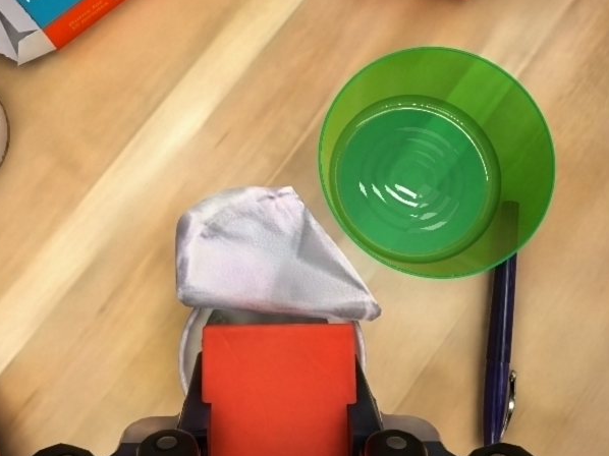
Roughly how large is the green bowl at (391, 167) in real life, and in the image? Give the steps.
Physical size ≈ 12.0 cm
Opposite edges: (318, 162), (554, 162)
Apparent size = 554 - 318 = 236 px
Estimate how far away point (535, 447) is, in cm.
32.0
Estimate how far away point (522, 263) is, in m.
0.334
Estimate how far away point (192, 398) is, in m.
0.134
